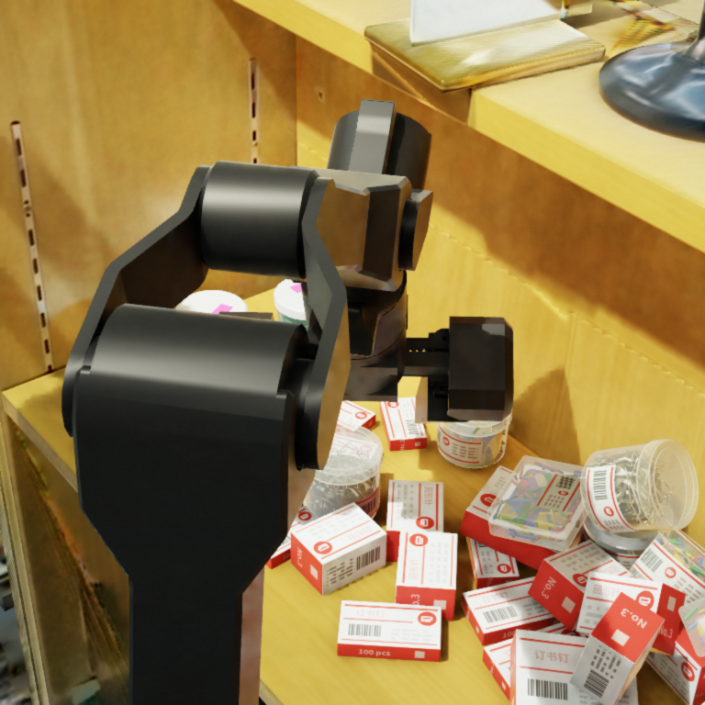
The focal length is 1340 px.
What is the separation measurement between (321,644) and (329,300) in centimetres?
44.4

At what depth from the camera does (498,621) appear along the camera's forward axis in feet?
2.775

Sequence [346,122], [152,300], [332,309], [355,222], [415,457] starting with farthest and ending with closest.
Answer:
1. [415,457]
2. [346,122]
3. [355,222]
4. [152,300]
5. [332,309]

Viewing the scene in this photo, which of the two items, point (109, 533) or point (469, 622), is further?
point (469, 622)

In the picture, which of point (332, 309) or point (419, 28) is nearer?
point (332, 309)

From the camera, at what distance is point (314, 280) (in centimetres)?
46.3

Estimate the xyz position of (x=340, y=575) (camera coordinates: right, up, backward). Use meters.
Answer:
(-0.008, -0.146, -0.877)

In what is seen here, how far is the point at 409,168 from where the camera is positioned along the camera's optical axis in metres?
0.739

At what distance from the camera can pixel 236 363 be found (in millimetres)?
408

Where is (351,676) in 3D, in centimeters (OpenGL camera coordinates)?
(-0.1, -19.9, -82.3)

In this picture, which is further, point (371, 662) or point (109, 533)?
point (371, 662)

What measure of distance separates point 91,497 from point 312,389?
7.9 centimetres

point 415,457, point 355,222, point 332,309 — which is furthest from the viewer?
point 415,457

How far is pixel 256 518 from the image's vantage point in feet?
1.369

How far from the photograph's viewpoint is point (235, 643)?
17.41 inches

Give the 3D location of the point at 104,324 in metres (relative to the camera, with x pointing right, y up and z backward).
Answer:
(-0.081, 0.009, -0.440)

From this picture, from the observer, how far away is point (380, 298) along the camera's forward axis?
27.45 inches

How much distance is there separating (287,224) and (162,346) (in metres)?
0.078

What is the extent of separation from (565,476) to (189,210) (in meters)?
0.481

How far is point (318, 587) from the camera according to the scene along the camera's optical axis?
2.879 ft

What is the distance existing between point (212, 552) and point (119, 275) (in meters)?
0.098

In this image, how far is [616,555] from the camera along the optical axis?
87.8 centimetres

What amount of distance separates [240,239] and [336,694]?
0.421 m
